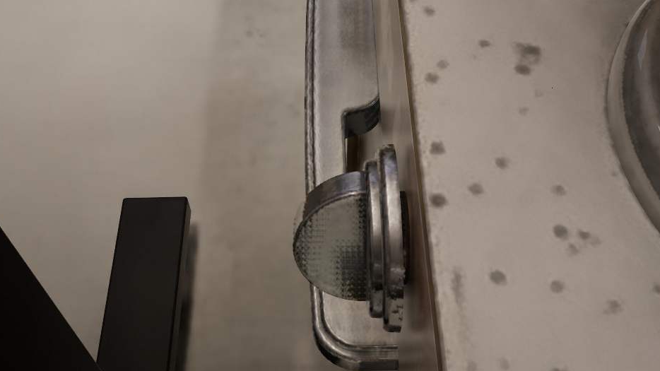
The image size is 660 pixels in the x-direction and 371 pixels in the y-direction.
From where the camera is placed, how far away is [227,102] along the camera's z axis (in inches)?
36.79

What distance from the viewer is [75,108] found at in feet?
3.052

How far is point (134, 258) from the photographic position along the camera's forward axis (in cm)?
75.8

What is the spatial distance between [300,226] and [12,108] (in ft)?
2.670

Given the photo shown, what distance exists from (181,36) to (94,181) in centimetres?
24.4

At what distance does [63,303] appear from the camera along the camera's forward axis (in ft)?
2.551

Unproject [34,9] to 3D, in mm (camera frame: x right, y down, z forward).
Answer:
(-398, -237, 1033)

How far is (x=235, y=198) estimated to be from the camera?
0.852 metres

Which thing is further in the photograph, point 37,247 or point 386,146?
point 37,247

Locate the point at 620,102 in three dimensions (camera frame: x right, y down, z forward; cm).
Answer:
(6.8, -1.9, 17.9)

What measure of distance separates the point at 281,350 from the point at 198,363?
0.081m

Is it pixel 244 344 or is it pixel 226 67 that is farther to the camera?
pixel 226 67

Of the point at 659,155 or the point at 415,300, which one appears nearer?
the point at 659,155

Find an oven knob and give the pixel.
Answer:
(333, 240)

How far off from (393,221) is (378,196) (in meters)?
0.011

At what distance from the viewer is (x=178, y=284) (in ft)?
2.440

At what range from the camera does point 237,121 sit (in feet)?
3.010

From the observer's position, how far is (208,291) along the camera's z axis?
0.785m
